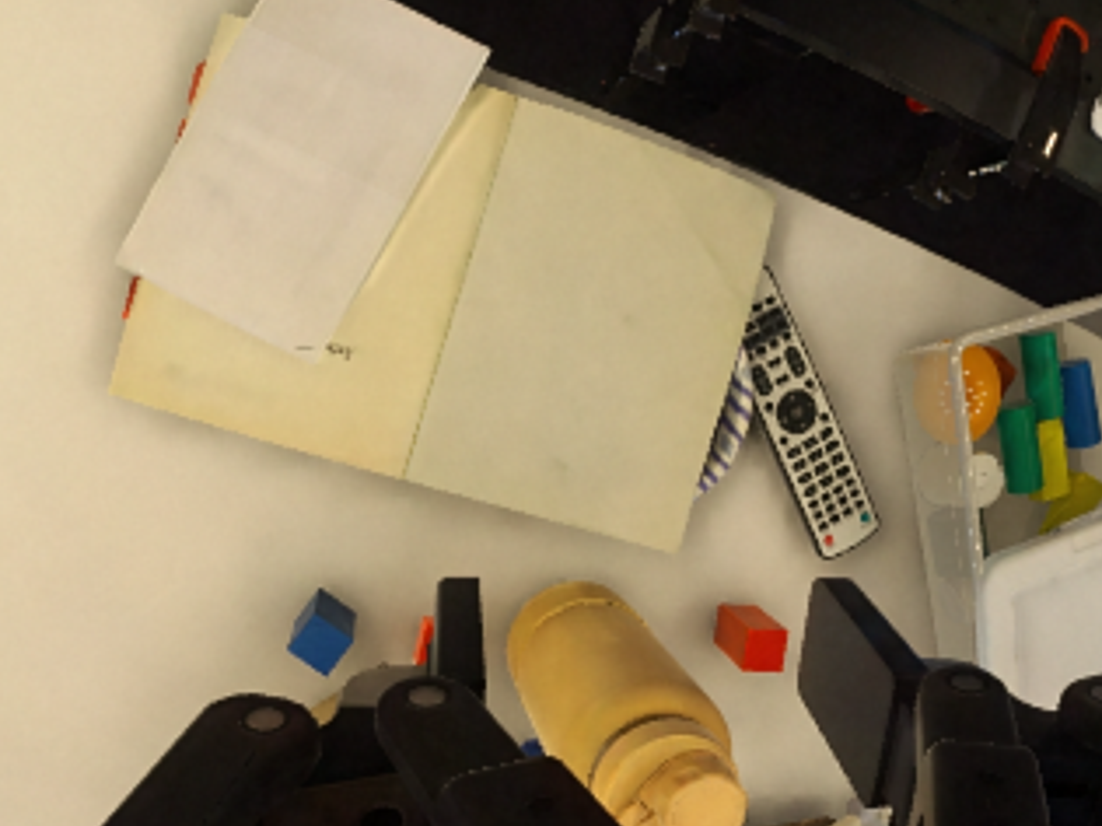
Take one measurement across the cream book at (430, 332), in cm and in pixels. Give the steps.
True size: about 23.9 cm
Edge pixels: (390, 475), (499, 91)
Size in the image = sqrt((499 - 390)^2 + (475 - 91)^2) = 399 px
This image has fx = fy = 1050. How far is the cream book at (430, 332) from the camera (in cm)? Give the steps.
Distance = focal length * true size / size in the image = 1050 * 23.9 / 399 = 62.9 cm
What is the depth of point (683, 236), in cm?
62.9
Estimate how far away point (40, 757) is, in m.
0.66
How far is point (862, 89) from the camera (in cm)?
143.7
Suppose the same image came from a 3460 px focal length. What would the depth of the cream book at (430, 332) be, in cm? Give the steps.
Distance = focal length * true size / size in the image = 3460 * 23.9 / 399 = 207.3 cm
